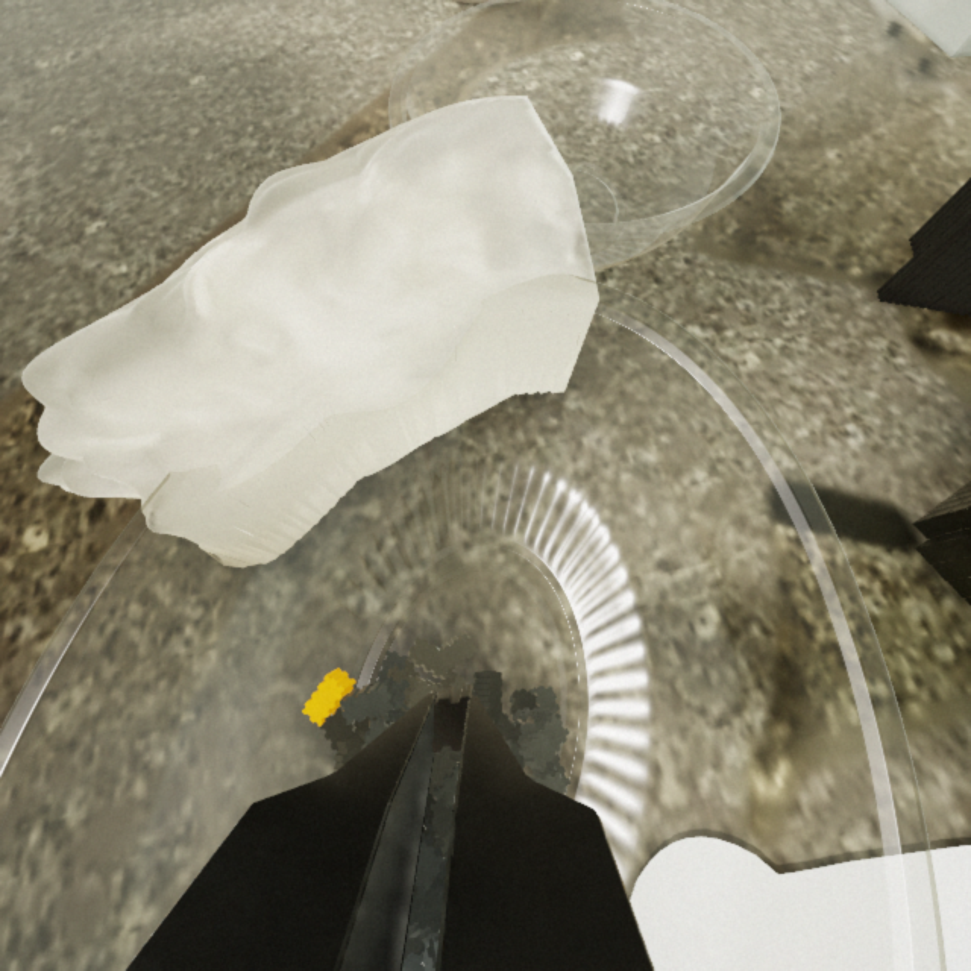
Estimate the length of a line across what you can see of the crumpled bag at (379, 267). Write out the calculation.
Real span ~ 14.2 cm
Endpoints: (37, 438), (570, 172)
Apparent span = sqrt((570 - 37)**2 + (438 - 172)**2) = 596 px
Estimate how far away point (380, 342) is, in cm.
10.4
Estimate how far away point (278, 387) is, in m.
0.098
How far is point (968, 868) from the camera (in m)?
0.108
